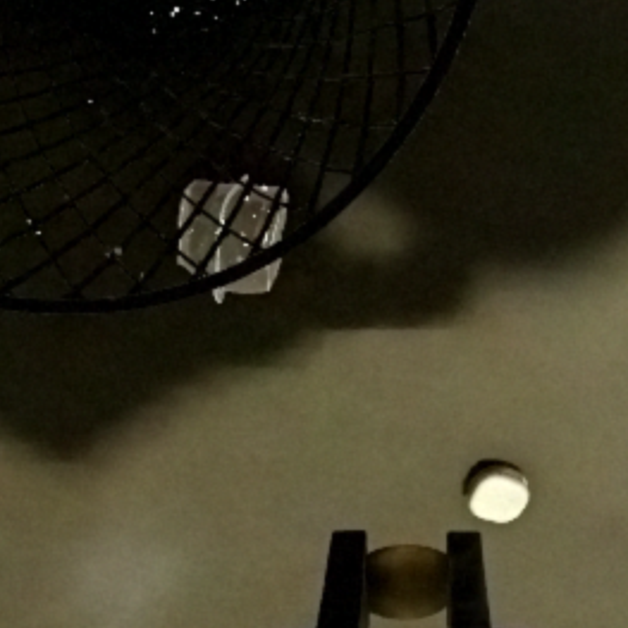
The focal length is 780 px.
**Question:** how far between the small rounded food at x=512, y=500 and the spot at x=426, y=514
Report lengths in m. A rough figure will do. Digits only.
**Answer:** 0.04

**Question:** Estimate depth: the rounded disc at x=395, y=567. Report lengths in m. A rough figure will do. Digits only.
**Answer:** 0.15

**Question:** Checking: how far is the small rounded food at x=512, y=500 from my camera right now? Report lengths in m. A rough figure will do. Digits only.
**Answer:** 0.31

